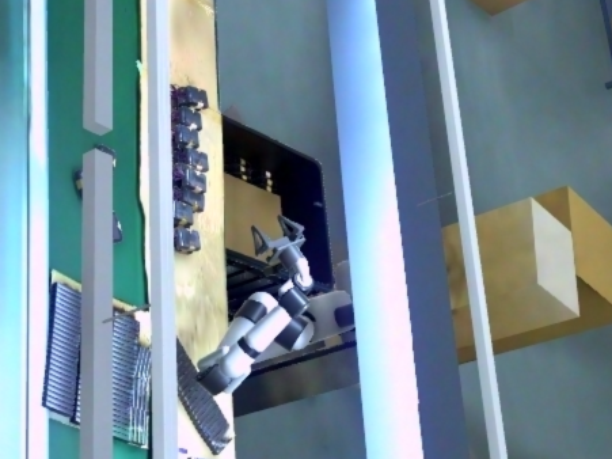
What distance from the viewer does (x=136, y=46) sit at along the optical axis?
137.98 inches

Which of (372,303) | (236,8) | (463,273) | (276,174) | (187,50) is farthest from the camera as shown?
(236,8)

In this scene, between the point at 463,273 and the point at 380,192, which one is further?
the point at 463,273

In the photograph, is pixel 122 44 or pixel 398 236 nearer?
pixel 398 236

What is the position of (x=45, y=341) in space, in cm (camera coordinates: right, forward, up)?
(-62.5, 285.9, -26.9)

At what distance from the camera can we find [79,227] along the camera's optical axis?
10.127 feet

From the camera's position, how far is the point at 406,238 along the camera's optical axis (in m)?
2.717

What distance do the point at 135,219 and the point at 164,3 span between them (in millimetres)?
1329

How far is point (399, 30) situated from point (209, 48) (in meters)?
0.937

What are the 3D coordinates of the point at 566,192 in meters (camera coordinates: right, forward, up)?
(1.070, 4.979, 0.154)

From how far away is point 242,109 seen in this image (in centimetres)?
515.3

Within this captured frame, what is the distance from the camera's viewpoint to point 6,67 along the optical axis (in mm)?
3040

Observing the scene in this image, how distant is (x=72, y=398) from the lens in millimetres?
2856

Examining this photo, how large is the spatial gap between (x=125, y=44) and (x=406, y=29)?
88.7 cm

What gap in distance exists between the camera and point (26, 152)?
9.867 feet

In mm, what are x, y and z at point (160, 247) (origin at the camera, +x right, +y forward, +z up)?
(-220, 1814, -28)

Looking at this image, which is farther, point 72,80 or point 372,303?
point 72,80

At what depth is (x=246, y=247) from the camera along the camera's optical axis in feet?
12.929

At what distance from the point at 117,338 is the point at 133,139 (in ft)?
2.069

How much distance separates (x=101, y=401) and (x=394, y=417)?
112.2 centimetres

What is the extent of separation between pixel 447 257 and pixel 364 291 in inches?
74.02

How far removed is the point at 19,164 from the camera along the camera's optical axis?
2976mm

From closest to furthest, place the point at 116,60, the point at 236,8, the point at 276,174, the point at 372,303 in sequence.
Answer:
the point at 372,303, the point at 116,60, the point at 276,174, the point at 236,8
